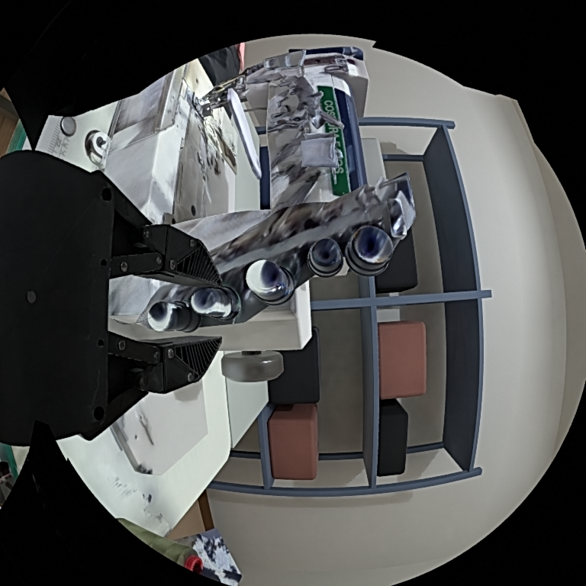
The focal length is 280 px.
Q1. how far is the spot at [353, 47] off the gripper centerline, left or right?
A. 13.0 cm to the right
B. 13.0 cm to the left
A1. A. 13.0 cm to the right

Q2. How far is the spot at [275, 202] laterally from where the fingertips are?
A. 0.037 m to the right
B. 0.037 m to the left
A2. A. 0.037 m to the right

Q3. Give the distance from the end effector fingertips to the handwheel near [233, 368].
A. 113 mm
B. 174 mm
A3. B. 174 mm

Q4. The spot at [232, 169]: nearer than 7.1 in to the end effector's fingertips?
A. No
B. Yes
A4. A. No

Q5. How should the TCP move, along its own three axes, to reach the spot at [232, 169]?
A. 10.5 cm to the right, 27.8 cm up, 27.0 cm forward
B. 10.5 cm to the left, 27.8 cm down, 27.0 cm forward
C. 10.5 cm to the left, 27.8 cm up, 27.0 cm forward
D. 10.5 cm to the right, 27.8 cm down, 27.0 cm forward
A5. C. 10.5 cm to the left, 27.8 cm up, 27.0 cm forward

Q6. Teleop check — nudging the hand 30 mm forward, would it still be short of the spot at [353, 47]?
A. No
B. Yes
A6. B. Yes

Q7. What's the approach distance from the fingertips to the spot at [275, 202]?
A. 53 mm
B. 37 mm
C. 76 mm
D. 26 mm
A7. A. 53 mm

